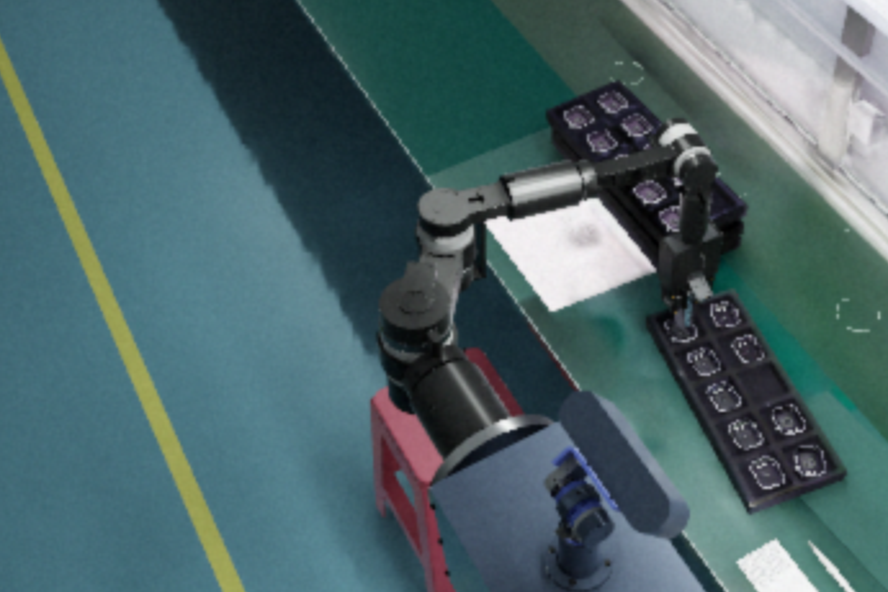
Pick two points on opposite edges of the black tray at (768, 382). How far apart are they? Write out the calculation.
Actual size ≈ 17.7 cm
Edges: (698, 423), (787, 374)
Apparent size = √((787 - 698)² + (423 - 374)²) = 102 px
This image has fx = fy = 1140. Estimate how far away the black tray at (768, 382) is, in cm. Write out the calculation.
Distance = focal length × actual size / apparent size = 1140 × 17.7 / 102 = 197.8 cm
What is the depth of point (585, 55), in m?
2.453
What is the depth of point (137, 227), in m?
3.131
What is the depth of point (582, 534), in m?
1.001
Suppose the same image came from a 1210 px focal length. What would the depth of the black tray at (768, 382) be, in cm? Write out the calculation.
Distance = focal length × actual size / apparent size = 1210 × 17.7 / 102 = 210.0 cm
